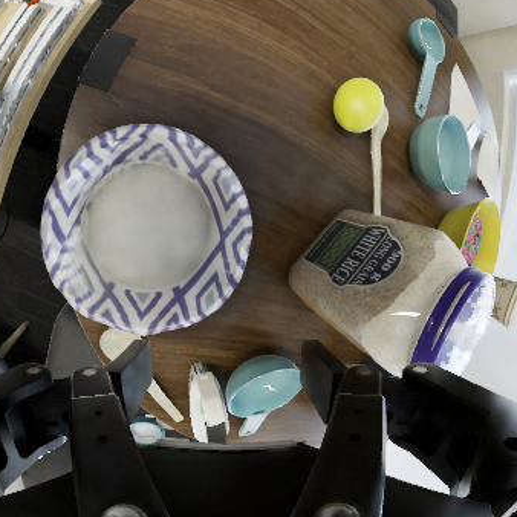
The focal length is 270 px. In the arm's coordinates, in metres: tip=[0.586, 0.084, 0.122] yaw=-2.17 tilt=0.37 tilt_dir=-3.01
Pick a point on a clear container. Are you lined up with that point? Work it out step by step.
Clear container: pixel (409, 277)
Spot straight below the gripper: (192, 280)
Error right in the picture ~ 0.115 m
Error up in the picture ~ 0.028 m
Picture right, in the arm's axes = (cos(yaw), sin(yaw)) = (cos(-2.17), sin(-2.17)) = (-0.564, -0.826)
Picture up, in the arm's axes = (-sin(yaw), cos(yaw)) = (0.826, -0.564)
Move = error right * picture right + error up * picture up = 0.115 * (-0.564, -0.826) + 0.028 * (0.826, -0.564) = (-0.042, -0.111) m
Target = tip + move = (0.586, 0.084) + (-0.042, -0.111) = (0.544, -0.027) m
Distance to move = sqrt((-0.042)**2 + (-0.111)**2) = 0.119 m
Lined up (within 0.02 m)? 0.119 >= 0.02, so no
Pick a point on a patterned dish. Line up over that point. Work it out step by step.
Patterned dish: pixel (126, 266)
Spot straight below the gripper: (192, 280)
Error right in the picture ~ -0.054 m
Error up in the picture ~ 0.012 m
Picture right, in the arm's axes = (cos(yaw), sin(yaw)) = (cos(-2.17), sin(-2.17)) = (-0.564, -0.826)
Picture up, in the arm's axes = (-sin(yaw), cos(yaw)) = (0.826, -0.564)
Move = error right * picture right + error up * picture up = -0.054 * (-0.564, -0.826) + 0.012 * (0.826, -0.564) = (0.040, 0.038) m
Target = tip + move = (0.586, 0.084) + (0.040, 0.038) = (0.626, 0.122) m
Distance to move = sqrt(0.040**2 + 0.038**2) = 0.055 m
Lined up already (within 0.02 m)? 0.055 >= 0.02, so no
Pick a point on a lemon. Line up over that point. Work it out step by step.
Lemon: pixel (349, 103)
Spot straight below the gripper: (192, 280)
Error right in the picture ~ 0.128 m
Error up in the picture ~ 0.150 m
Picture right, in the arm's axes = (cos(yaw), sin(yaw)) = (cos(-2.17), sin(-2.17)) = (-0.564, -0.826)
Picture up, in the arm's axes = (-sin(yaw), cos(yaw)) = (0.826, -0.564)
Move = error right * picture right + error up * picture up = 0.128 * (-0.564, -0.826) + 0.150 * (0.826, -0.564) = (0.052, -0.190) m
Target = tip + move = (0.586, 0.084) + (0.052, -0.190) = (0.638, -0.106) m
Distance to move = sqrt(0.052**2 + (-0.190)**2) = 0.197 m
Lined up already (within 0.02 m)? 0.197 >= 0.02, so no
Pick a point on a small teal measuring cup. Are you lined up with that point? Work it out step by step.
Small teal measuring cup: pixel (427, 32)
Spot straight below the gripper: (192, 280)
Error right in the picture ~ 0.306 m
Error up in the picture ~ 0.309 m
Picture right, in the arm's axes = (cos(yaw), sin(yaw)) = (cos(-2.17), sin(-2.17)) = (-0.564, -0.826)
Picture up, in the arm's axes = (-sin(yaw), cos(yaw)) = (0.826, -0.564)
Move = error right * picture right + error up * picture up = 0.306 * (-0.564, -0.826) + 0.309 * (0.826, -0.564) = (0.083, -0.427) m
Target = tip + move = (0.586, 0.084) + (0.083, -0.427) = (0.669, -0.343) m
Distance to move = sqrt(0.083**2 + (-0.427)**2) = 0.435 m
Lined up (within 0.02 m)? 0.435 >= 0.02, so no
